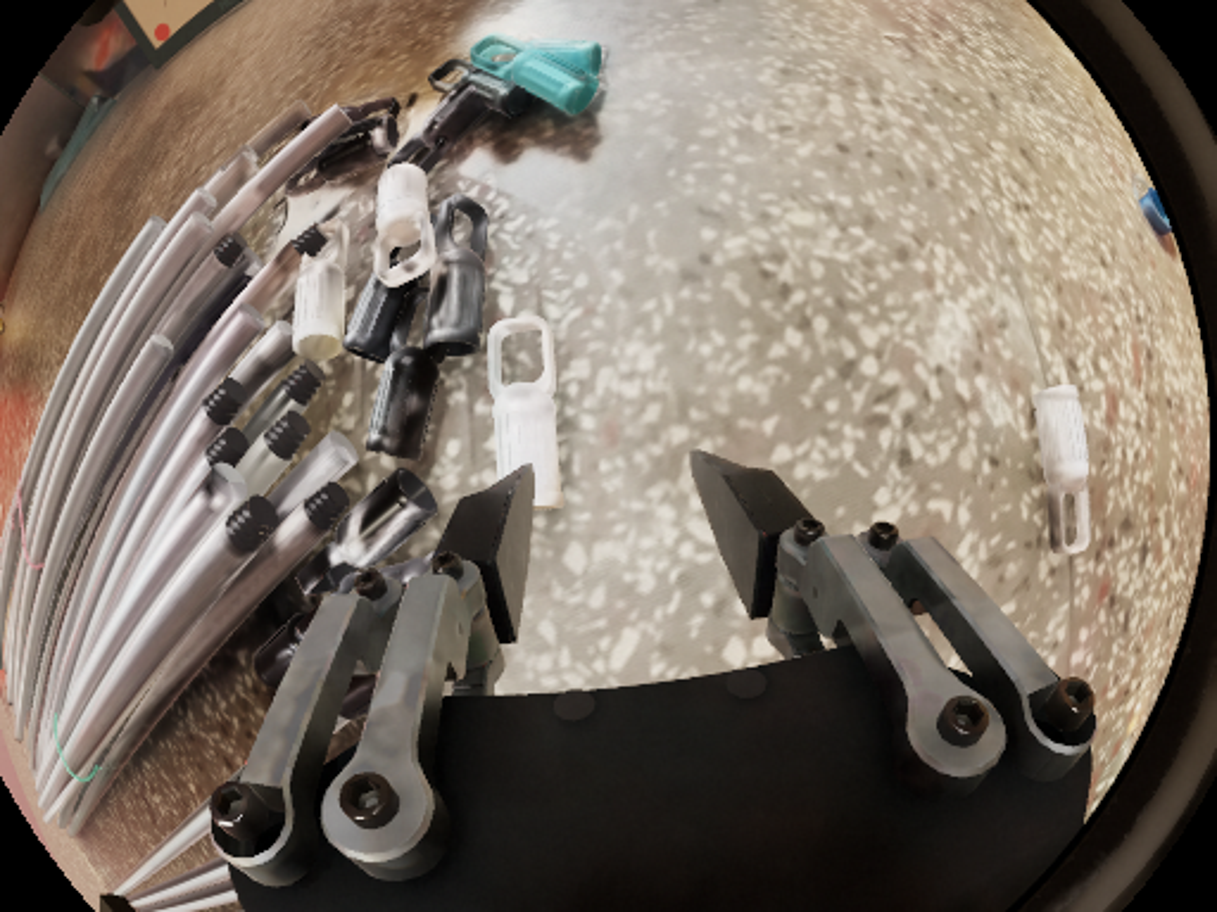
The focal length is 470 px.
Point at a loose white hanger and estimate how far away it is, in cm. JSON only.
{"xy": [521, 409], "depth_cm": 18.6}
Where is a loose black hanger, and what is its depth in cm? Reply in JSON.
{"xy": [402, 435], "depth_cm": 19.4}
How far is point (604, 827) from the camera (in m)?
0.033
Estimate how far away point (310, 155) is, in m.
0.220
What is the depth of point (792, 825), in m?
0.030
